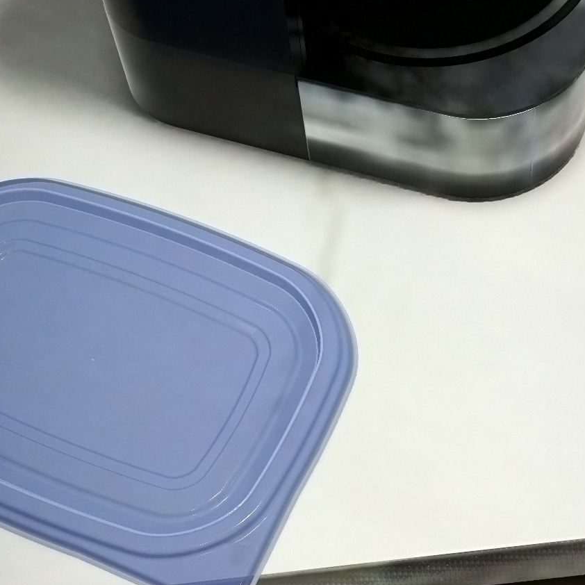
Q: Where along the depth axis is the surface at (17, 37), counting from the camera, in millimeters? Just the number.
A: 522
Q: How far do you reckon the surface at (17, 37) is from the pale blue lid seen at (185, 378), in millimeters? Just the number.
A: 166
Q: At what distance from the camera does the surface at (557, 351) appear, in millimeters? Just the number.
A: 429
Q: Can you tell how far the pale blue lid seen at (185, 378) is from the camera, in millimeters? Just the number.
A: 435
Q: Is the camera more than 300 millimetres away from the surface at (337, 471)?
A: Yes.
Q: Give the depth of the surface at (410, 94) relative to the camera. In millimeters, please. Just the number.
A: 431
